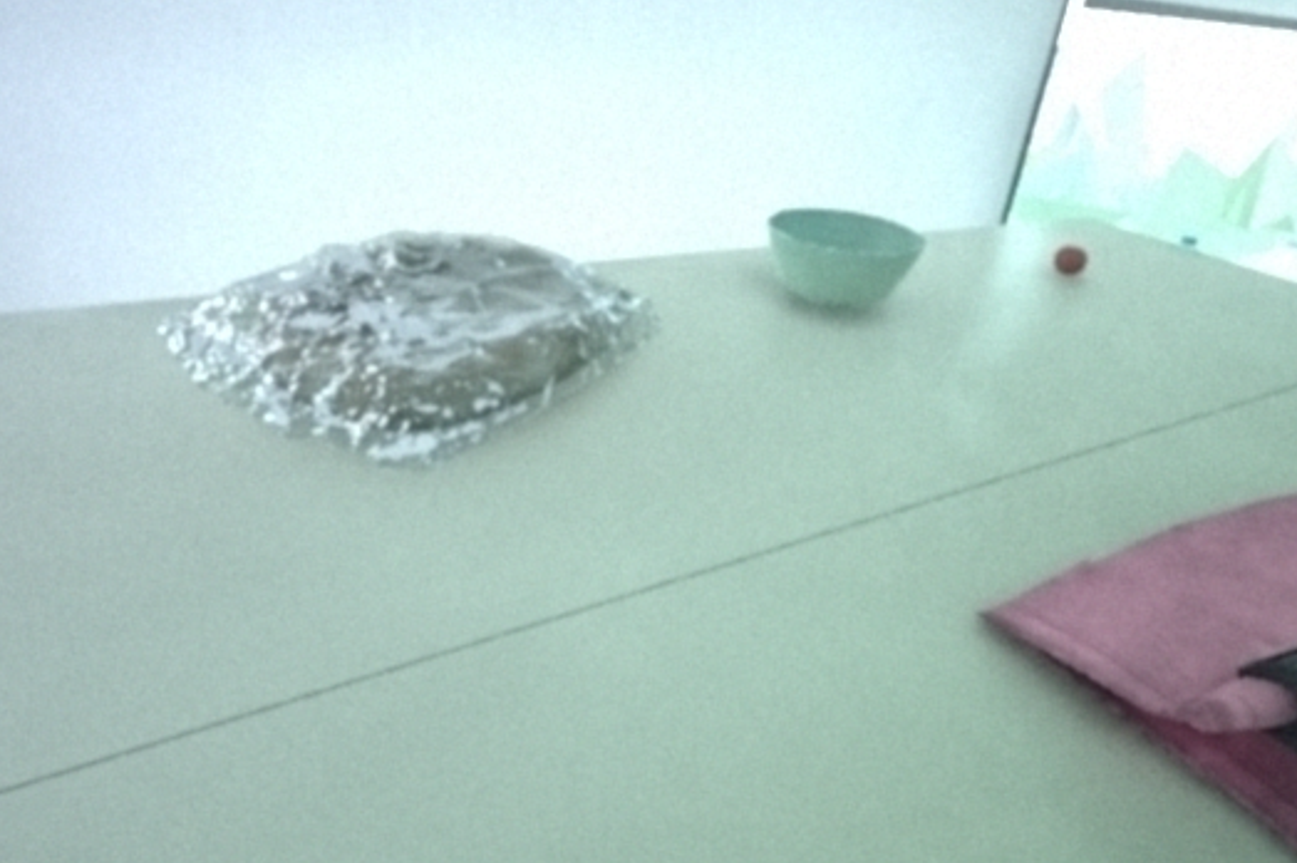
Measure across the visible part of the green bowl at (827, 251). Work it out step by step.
Physical size ≈ 11.5 cm
Edge pixels: (774, 257), (917, 257)
Size in pixels = 917 − 774 = 143 px
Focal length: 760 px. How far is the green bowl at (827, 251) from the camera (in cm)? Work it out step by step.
Distance from the camera = focal length × physical size / size in pixels = 760 × 11.5 / 143 = 61.1 cm
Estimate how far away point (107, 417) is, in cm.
41.0
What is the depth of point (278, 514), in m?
0.351
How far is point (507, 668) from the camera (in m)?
0.284
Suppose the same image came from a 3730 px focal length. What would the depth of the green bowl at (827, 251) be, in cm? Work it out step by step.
Distance from the camera = focal length × physical size / size in pixels = 3730 × 11.5 / 143 = 300.0 cm
